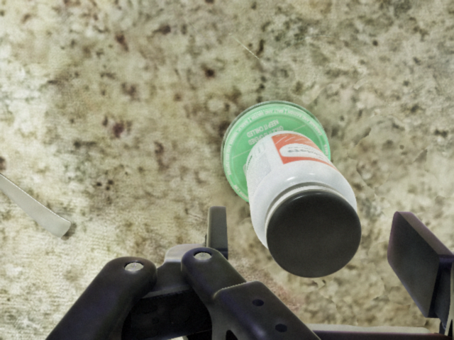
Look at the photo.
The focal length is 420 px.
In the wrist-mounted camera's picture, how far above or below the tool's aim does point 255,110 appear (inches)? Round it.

1 inch up

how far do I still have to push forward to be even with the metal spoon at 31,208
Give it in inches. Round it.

5 inches

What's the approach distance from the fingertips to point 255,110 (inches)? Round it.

4 inches

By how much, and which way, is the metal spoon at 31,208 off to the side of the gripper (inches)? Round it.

7 inches to the left

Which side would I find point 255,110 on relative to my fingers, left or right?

left

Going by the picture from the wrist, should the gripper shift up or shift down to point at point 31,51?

up

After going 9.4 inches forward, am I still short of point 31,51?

no

